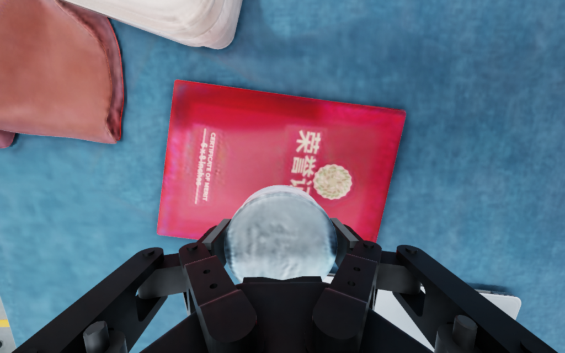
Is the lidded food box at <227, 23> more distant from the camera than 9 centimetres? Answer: Yep.
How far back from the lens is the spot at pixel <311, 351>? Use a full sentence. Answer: The estimated depth of the spot at pixel <311, 351> from the camera is 5.1 centimetres.
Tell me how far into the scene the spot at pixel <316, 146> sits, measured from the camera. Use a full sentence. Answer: The depth at the spot at pixel <316, 146> is 19.8 centimetres.
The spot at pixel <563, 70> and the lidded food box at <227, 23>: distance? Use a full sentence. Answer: distance from the spot at pixel <563, 70> to the lidded food box at <227, 23> is roughly 32.4 centimetres
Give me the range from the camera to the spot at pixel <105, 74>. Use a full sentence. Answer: The estimated depth of the spot at pixel <105, 74> from the camera is 18.4 centimetres.
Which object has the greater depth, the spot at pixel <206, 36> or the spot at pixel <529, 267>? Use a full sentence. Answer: Of the spot at pixel <206, 36> and the spot at pixel <529, 267>, the more remote from the camera is the spot at pixel <529, 267>.
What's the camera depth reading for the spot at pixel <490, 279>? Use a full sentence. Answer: Relative to the camera, the spot at pixel <490, 279> sits at a depth of 24.0 centimetres.
